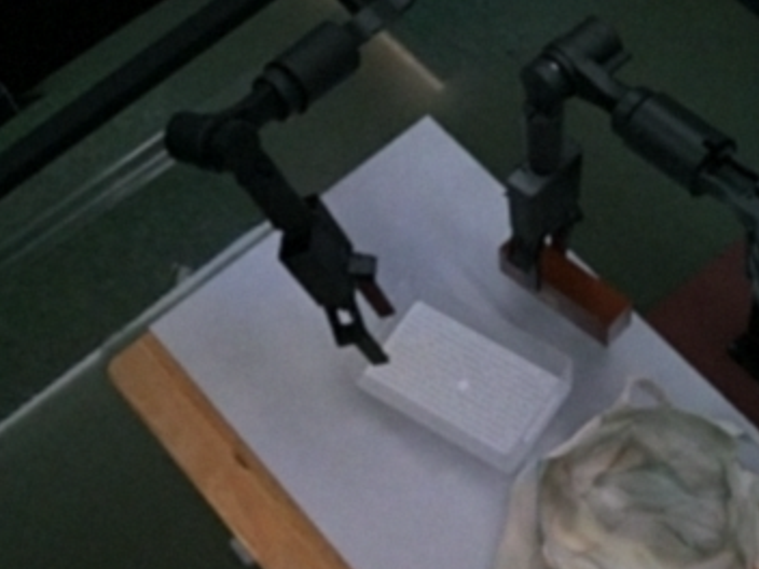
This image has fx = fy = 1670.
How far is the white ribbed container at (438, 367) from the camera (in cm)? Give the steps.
True span: about 26.2 cm
Opposite edges: (383, 325), (548, 422)
Span in the image = sqrt((548 - 383)^2 + (422 - 325)^2) = 191 px
Distance from the camera = focal length * true span / span in the image = 1670 * 26.2 / 191 = 229.1 cm
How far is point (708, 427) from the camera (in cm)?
201.7
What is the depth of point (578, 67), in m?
1.79
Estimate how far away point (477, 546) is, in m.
2.08
